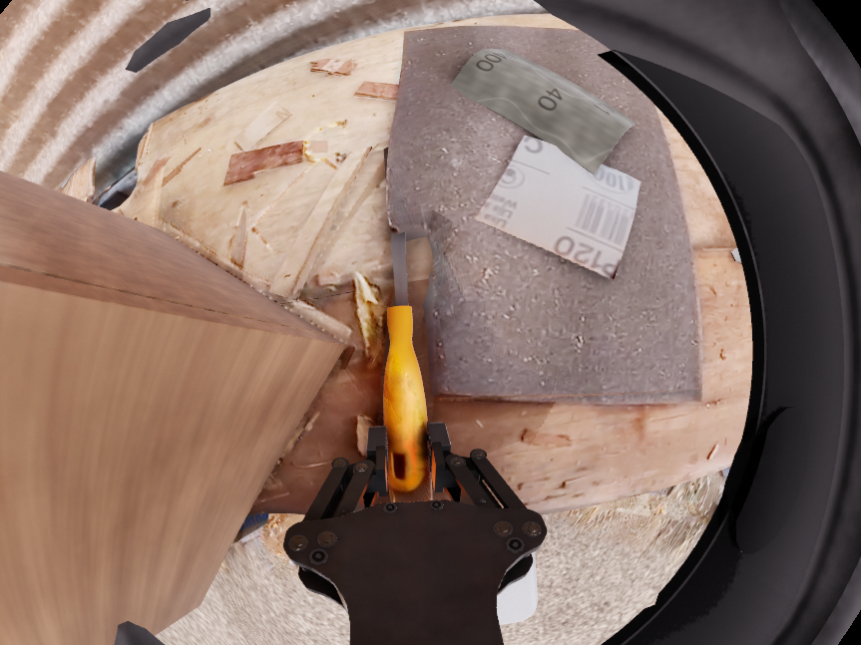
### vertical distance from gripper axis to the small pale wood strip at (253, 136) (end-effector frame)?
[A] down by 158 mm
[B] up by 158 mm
B

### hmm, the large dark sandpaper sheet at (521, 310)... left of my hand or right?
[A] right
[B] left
A

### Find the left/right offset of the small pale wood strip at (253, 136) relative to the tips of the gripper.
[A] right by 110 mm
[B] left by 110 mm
B

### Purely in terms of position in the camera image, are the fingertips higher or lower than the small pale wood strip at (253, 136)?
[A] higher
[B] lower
B

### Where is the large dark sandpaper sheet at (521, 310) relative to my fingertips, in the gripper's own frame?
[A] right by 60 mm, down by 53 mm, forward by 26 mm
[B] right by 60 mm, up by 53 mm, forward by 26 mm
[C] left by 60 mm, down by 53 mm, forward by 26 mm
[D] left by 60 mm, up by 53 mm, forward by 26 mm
B

